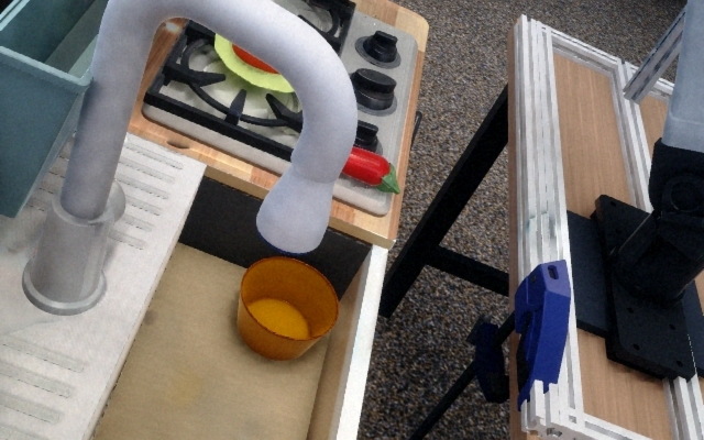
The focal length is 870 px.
Q1. What's the range from the camera to the red pepper at (356, 164) (mm)?
A1. 699 millimeters

Q2. How far from the camera would you say the stove knob at (367, 90) is (mm)?
A2. 793 millimeters

Q3. Work out how much farther point (505, 77) lies from the camera than point (67, 109) does. Answer in mm.
A3. 1676 millimeters

